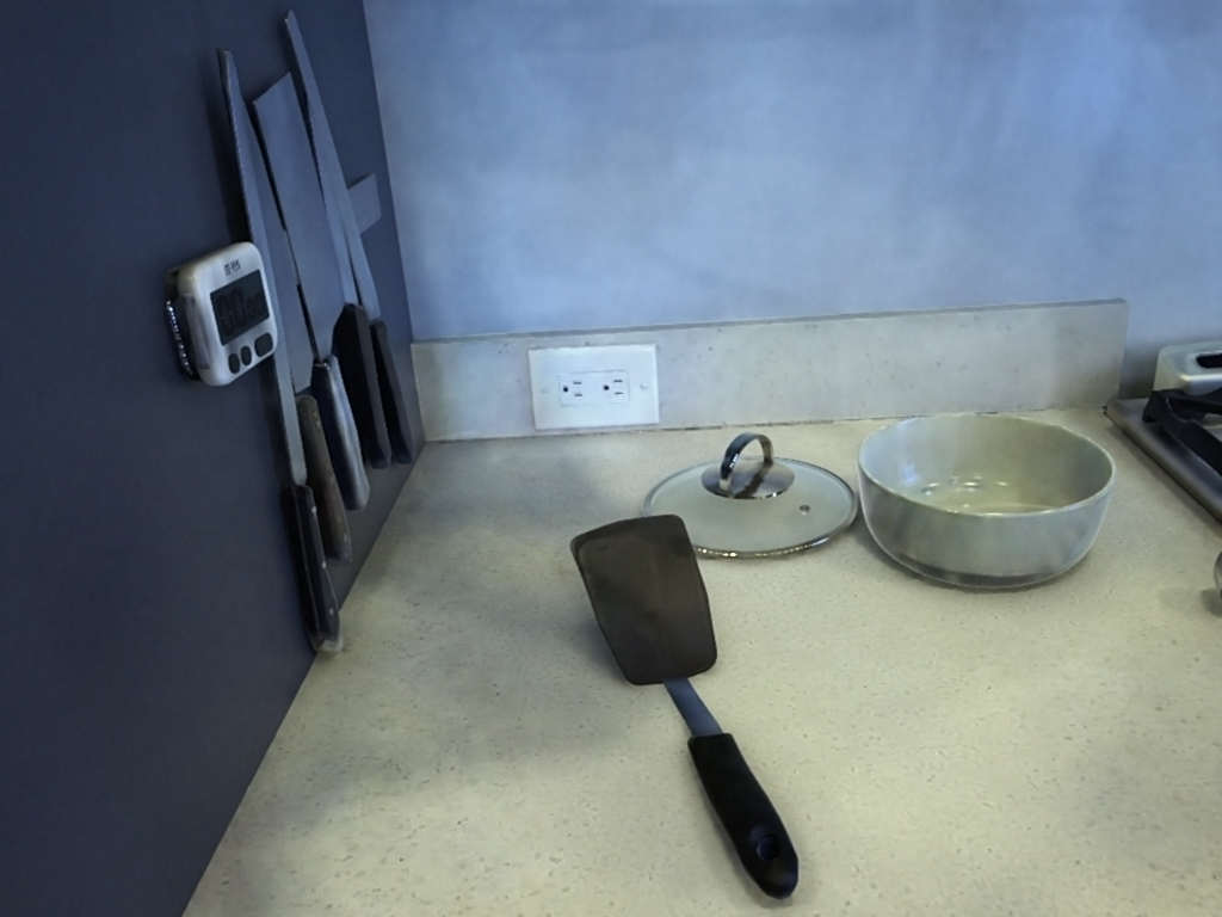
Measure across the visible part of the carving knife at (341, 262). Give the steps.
Physical size: about 24.7 cm
Edge pixels: (321, 145), (377, 468)
Size in pixels = sqrt((377 - 321)^2 + (468 - 145)^2) = 328 px
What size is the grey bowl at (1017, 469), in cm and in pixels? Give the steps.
Physical size: about 16.3 cm
Edge pixels: (861, 500), (1109, 500)
Size in pixels = 1109 - 861 = 248 px
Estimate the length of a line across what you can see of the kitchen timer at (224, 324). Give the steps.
Physical size: about 6.3 cm
Edge pixels: (205, 255), (239, 374)
Size in pixels = sqrt((239 - 205)^2 + (374 - 255)^2) = 124 px
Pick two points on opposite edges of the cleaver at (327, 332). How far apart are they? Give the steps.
Physical size: about 29.7 cm
Edge pixels: (273, 83), (365, 507)
Size in pixels = sqrt((365 - 273)^2 + (507 - 83)^2) = 434 px
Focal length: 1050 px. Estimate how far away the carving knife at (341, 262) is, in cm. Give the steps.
Distance from the camera = focal length * physical size / size in pixels = 1050 * 24.7 / 328 = 79.1 cm
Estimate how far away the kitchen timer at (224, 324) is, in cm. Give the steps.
Distance from the camera = focal length * physical size / size in pixels = 1050 * 6.3 / 124 = 53.3 cm
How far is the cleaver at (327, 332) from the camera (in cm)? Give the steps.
Distance from the camera = focal length * physical size / size in pixels = 1050 * 29.7 / 434 = 71.9 cm
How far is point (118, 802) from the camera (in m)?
0.461
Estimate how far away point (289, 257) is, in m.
0.662
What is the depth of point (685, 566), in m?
0.703
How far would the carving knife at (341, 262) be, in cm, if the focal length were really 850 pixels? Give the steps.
Distance from the camera = focal length * physical size / size in pixels = 850 * 24.7 / 328 = 64.0 cm
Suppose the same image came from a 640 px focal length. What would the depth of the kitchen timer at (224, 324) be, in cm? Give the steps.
Distance from the camera = focal length * physical size / size in pixels = 640 * 6.3 / 124 = 32.5 cm
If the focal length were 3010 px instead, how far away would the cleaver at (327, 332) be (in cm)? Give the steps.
Distance from the camera = focal length * physical size / size in pixels = 3010 * 29.7 / 434 = 206.0 cm
